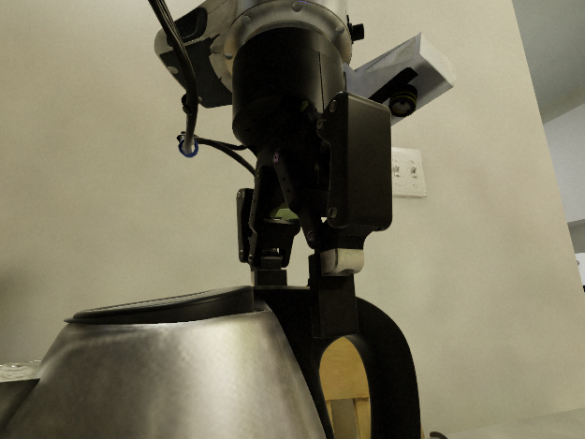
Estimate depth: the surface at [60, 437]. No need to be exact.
about 0.08m
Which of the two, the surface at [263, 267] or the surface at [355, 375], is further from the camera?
the surface at [355, 375]
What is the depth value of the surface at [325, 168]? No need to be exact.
about 0.17m
